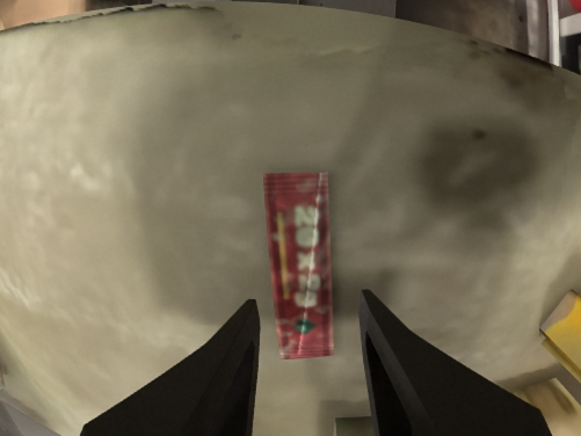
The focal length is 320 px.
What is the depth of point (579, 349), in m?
0.11
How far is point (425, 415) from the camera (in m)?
0.04
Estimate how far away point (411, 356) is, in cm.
6.1
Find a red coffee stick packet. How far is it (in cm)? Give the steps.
Location: (287, 222)
Edges: (270, 266), (331, 263)
Apparent size = √((331 − 270)² + (266 − 263)²) = 61 px
Real size ≈ 2.4 cm
Depth = focal length × real size / apparent size = 320 × 2.4 / 61 = 12.6 cm
